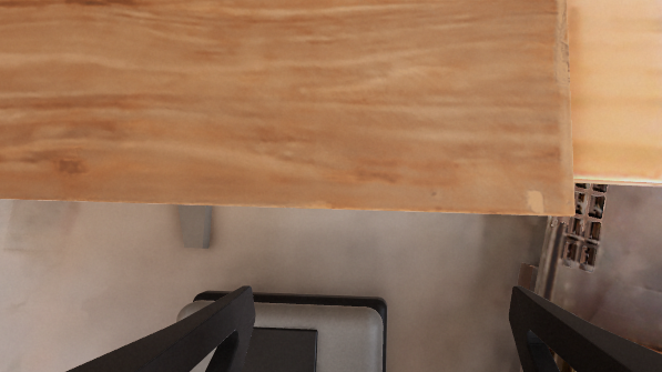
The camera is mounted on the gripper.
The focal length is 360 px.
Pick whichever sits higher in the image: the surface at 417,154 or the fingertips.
The surface at 417,154.
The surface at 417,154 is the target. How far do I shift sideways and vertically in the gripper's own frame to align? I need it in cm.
1.8cm to the right, 3.1cm up.
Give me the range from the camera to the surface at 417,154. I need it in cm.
Roughly 18.0cm.
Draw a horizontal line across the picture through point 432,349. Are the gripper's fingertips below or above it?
Above.
